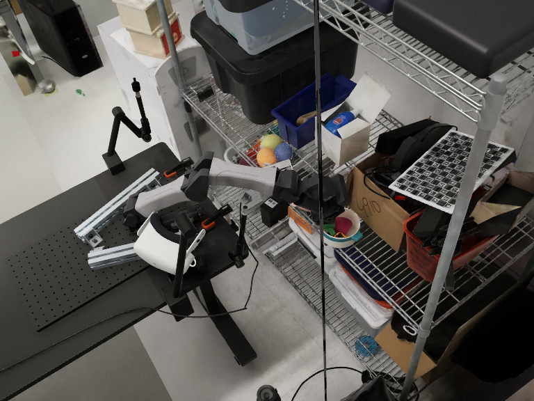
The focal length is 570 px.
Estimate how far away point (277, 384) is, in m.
2.262
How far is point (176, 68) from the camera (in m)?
2.207
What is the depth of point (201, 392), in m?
2.268
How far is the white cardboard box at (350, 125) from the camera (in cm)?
194.8
